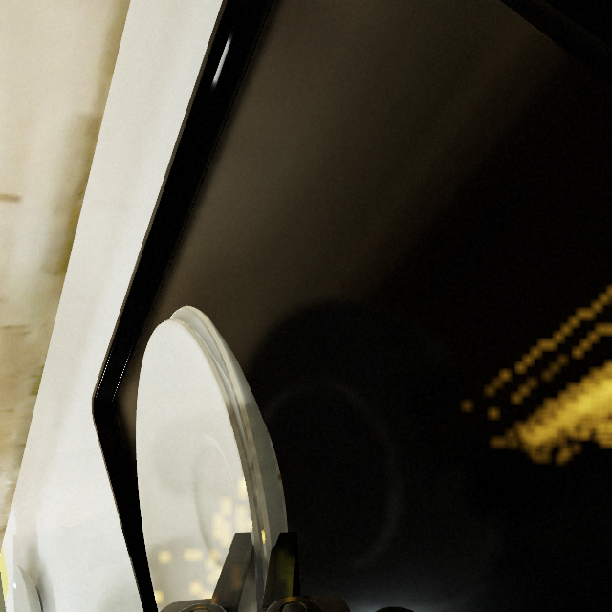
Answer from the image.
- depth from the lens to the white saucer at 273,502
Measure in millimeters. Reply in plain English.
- Roughly 146 mm.
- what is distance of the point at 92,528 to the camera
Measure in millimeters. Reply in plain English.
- Depth: 491 mm.
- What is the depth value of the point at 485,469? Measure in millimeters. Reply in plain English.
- I'd estimate 146 mm.
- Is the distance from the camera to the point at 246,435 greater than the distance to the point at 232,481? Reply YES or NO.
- NO
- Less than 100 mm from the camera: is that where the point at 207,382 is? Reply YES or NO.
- NO
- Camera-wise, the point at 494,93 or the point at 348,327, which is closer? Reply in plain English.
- Closer: the point at 494,93
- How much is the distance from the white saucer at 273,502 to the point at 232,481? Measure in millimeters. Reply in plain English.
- Straight line: 47 mm.
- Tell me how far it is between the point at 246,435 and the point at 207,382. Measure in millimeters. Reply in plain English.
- 55 mm or so.
